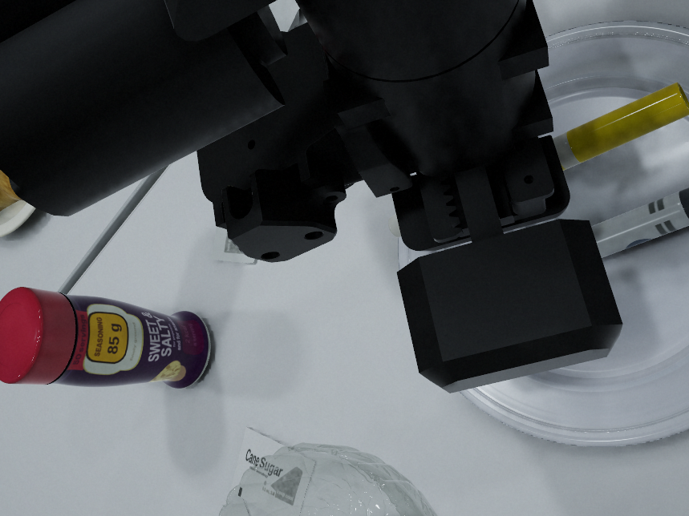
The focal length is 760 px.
more distant: point (374, 450) or point (38, 135): point (374, 450)
point (575, 441) distance from lens: 32.1 cm
point (214, 413)/point (289, 141) closer to camera: point (289, 141)
point (419, 352) z-depth: 23.3 cm
viewer distance to point (373, 223): 41.5 cm
Euclidean distance point (214, 413) to point (38, 135): 32.5 cm
